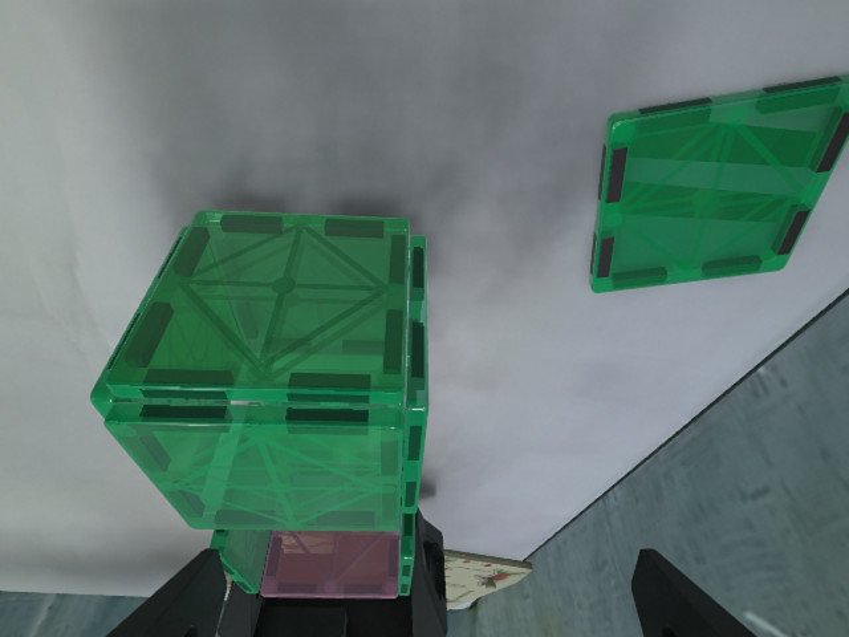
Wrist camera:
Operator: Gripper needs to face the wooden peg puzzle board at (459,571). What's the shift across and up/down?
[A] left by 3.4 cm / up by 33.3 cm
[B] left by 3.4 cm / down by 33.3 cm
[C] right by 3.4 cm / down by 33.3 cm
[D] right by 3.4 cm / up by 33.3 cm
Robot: C
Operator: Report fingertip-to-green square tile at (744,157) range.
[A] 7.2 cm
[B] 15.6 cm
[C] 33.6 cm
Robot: B
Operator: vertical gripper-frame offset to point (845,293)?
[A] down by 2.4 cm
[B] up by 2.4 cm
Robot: B
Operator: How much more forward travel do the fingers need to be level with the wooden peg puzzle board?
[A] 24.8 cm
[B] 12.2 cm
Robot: A
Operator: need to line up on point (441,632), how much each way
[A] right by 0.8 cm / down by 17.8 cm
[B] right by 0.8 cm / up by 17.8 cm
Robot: A
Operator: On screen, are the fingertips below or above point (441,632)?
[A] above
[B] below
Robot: A
